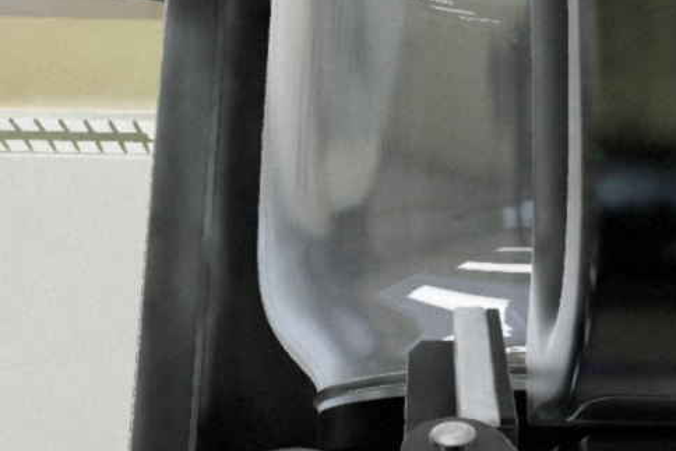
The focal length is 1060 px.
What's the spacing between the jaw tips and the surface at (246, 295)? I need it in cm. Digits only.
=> 15.1
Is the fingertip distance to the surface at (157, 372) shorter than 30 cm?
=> Yes
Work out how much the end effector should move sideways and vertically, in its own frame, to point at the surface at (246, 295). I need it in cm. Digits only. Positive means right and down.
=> -8.7, 4.0
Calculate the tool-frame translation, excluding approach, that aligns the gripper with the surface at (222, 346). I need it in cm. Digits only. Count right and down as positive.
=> -9.0, 4.6
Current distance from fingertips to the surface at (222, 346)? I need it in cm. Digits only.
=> 14.0
